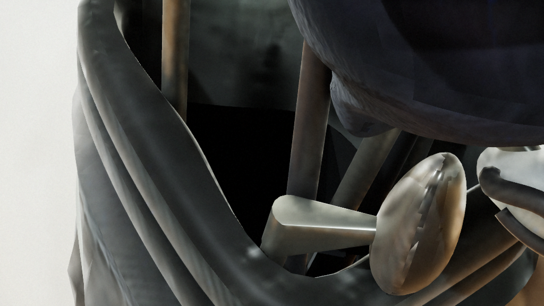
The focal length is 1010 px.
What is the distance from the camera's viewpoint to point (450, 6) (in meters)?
0.194

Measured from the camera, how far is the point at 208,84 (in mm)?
441

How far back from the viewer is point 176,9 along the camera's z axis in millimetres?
335

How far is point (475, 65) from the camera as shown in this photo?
19.1cm

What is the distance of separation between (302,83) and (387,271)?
60mm

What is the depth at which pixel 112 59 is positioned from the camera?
37.4cm

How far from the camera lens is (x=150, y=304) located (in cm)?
35.9

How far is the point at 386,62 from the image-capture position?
19.4 centimetres

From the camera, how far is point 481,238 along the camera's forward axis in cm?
32.6

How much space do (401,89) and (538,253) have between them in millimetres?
62

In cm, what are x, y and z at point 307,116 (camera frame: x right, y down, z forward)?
(1.0, -1.0, 28.5)

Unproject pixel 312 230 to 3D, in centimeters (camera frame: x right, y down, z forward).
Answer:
(1.2, 2.3, 29.6)

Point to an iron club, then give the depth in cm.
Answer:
(438, 190), 27.1 cm

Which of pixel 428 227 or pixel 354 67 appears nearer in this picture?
pixel 354 67

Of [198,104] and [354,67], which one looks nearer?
[354,67]

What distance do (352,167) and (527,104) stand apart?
13.9 centimetres

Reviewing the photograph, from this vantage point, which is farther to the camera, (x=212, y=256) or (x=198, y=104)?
(x=198, y=104)

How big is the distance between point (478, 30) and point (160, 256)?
184 millimetres
